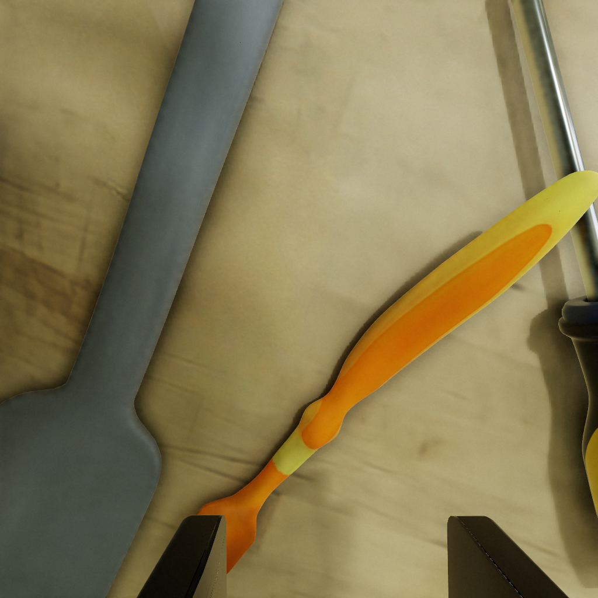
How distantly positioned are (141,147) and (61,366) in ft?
0.242

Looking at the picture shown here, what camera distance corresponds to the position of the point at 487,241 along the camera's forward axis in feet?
0.280

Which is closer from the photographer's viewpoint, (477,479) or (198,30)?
(198,30)

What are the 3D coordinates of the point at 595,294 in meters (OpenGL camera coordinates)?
(0.086, 0.001, -0.098)

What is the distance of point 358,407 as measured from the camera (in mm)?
112

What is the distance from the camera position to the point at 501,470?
0.115m

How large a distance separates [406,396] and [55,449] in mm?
111

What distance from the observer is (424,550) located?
0.382ft

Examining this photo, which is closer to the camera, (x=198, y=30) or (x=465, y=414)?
(x=198, y=30)

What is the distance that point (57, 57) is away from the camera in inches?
3.98

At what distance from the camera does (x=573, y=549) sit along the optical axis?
118mm

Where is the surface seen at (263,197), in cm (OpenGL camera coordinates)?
(-1.1, 3.2, -10.6)

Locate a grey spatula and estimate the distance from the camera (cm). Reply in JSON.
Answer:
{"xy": [87, 497], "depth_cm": 10.6}

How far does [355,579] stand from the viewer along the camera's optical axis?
11.7cm

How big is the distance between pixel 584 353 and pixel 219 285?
0.368 ft

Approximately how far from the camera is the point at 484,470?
0.377 ft
